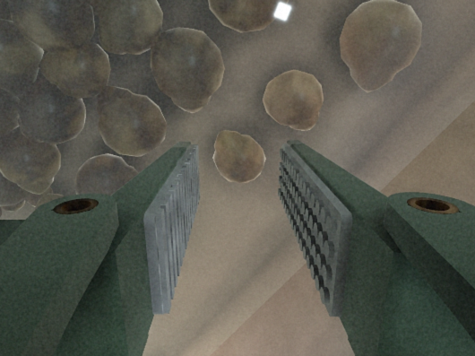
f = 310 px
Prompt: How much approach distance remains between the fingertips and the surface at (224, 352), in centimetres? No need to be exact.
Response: Close to 3 centimetres.

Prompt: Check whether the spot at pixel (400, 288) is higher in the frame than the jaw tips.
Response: No.

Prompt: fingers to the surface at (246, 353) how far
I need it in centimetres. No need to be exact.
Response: Close to 11 centimetres.

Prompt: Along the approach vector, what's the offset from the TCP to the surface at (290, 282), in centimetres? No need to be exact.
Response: Approximately 2 centimetres.

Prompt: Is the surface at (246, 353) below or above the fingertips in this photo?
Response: The surface at (246, 353) appears below the fingertips in the photo.

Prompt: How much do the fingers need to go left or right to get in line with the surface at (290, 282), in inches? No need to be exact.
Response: 1 inch to the right, approximately.

